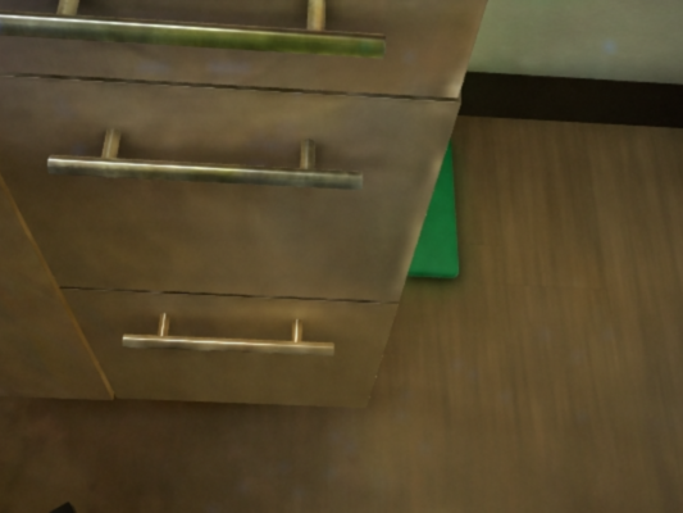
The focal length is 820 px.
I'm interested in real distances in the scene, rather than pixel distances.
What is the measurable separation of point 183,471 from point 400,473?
0.911ft

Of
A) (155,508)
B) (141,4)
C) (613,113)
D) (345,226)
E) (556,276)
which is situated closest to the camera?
(141,4)

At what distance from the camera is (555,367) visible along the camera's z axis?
1.147 meters

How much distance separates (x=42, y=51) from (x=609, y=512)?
35.53 inches

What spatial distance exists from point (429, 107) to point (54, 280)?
39.7cm

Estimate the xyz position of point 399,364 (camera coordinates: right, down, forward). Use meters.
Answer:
(0.080, 0.150, 1.132)

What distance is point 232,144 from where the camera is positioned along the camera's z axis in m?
0.536

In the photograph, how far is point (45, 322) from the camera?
79.1 cm

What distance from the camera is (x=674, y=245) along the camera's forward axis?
49.52 inches

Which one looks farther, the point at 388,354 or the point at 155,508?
the point at 388,354

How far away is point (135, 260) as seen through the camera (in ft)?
2.233

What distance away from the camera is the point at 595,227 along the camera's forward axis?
1.263 meters

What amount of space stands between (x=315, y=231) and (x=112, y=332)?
0.292 meters

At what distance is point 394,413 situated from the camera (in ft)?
3.603

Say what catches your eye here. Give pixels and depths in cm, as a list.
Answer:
- wooden furniture (226, 167): 51.2 cm

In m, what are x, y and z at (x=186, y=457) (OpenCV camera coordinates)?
(-0.199, 0.257, 1.051)

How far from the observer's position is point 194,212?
0.611 m

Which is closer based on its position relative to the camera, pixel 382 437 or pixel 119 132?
pixel 119 132
